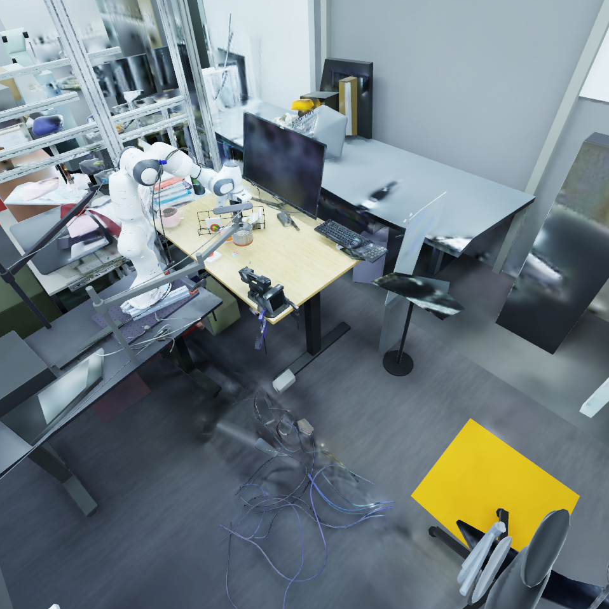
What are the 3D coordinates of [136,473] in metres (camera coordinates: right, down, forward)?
(-0.917, 0.927, 2.084)

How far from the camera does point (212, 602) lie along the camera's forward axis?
1.686 m

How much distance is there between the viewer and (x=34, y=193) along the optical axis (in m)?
2.391

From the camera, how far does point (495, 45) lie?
2.266 metres

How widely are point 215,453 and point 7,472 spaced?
99.0 cm

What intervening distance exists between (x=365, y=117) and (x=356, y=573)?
3.032 metres

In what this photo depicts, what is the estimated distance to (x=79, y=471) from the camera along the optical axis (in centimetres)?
210.7

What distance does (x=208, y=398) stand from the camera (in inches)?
93.88

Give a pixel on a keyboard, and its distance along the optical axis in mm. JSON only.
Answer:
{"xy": [367, 251], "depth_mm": 2011}

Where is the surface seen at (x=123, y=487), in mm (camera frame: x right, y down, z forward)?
(-969, 979, 2039)

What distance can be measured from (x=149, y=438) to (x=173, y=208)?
139.7 centimetres

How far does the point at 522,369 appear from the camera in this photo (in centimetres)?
243.0

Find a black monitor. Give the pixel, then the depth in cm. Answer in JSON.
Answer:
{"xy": [297, 185], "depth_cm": 224.3}

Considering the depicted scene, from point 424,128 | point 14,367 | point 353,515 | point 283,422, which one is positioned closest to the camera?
point 14,367

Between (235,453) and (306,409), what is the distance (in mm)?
474

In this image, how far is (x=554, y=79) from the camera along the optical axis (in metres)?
2.148

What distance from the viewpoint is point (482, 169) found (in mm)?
2730

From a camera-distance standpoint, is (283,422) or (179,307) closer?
(179,307)

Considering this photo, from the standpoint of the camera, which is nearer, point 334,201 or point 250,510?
point 250,510
